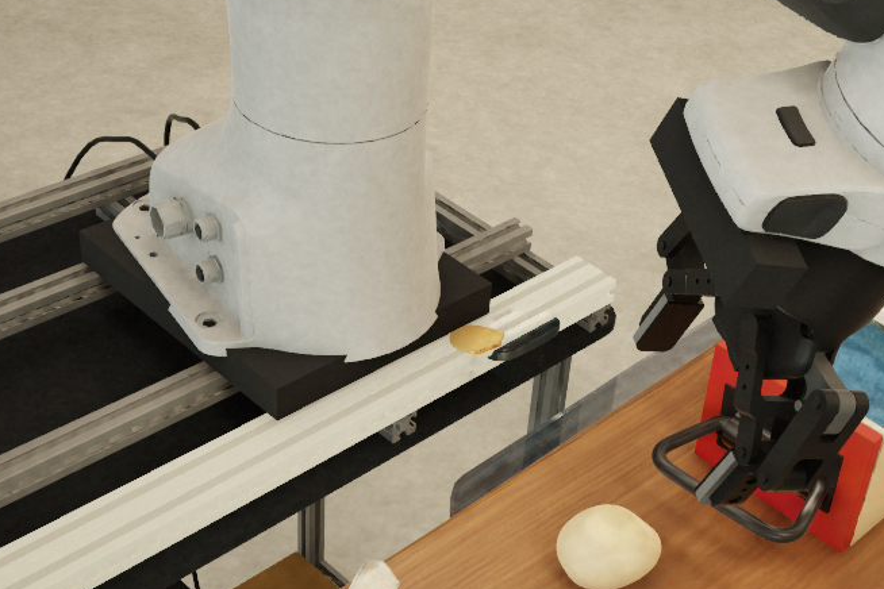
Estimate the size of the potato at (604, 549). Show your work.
Actual size ≈ 4.8 cm
Endpoints: (573, 582), (637, 517)
Apparent size = √((637 − 573)² + (582 − 517)²) = 91 px
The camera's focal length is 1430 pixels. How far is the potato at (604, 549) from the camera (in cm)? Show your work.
Depth = focal length × actual size ÷ apparent size = 1430 × 4.8 ÷ 91 = 75.4 cm
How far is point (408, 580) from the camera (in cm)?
76.4
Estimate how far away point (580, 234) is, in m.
2.270
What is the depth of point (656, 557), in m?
0.760
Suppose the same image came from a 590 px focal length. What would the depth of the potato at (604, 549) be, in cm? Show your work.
Depth = focal length × actual size ÷ apparent size = 590 × 4.8 ÷ 91 = 31.1 cm
